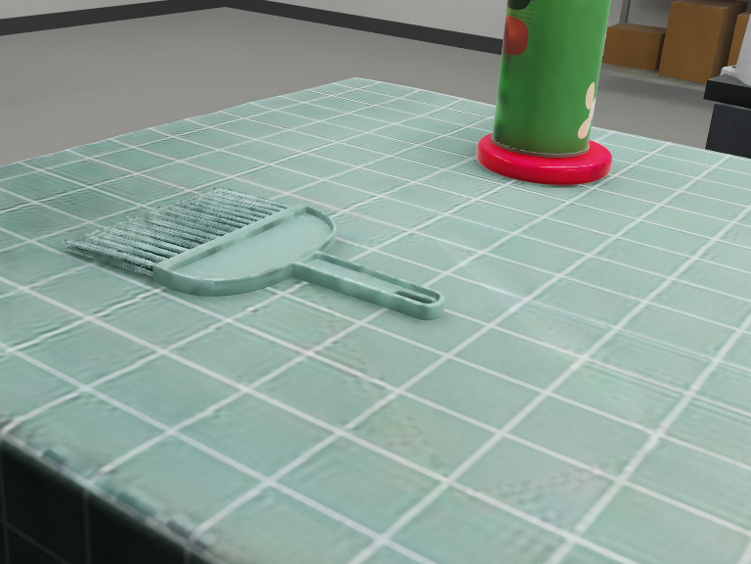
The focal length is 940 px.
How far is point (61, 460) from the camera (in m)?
0.329
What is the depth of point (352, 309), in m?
0.448
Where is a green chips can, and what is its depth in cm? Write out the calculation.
Position in the image: (563, 80)
Edge pixels: (499, 69), (598, 81)
Size in the image = sqrt((598 - 499)**2 + (81 - 69)**2) = 100 px
Actual size ~ 6.7 cm
Depth = focal length * actual size / size in the image = 940 * 6.7 / 100 = 63.0 cm
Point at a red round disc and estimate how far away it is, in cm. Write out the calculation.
Position in the image: (556, 167)
Edge pixels: (476, 156), (610, 165)
Size in the image = sqrt((610 - 476)**2 + (165 - 156)**2) = 134 px
Actual size ~ 9.4 cm
Depth = focal length * actual size / size in the image = 940 * 9.4 / 134 = 65.9 cm
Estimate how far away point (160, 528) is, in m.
0.302
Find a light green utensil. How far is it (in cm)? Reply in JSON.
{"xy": [259, 233], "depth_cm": 51.4}
